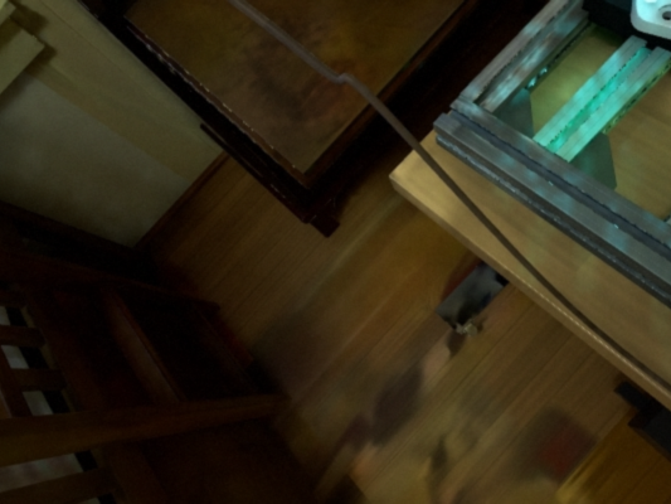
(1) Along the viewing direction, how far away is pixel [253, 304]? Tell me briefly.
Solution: Pixel [253, 304] sits about 128 centimetres away.
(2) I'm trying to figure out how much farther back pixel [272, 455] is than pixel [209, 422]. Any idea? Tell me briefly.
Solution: Roughly 22 centimetres farther from the camera.
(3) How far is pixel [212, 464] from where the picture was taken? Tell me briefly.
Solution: Maybe 87 centimetres.
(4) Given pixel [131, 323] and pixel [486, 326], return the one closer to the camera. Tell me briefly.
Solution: Pixel [131, 323], I think.
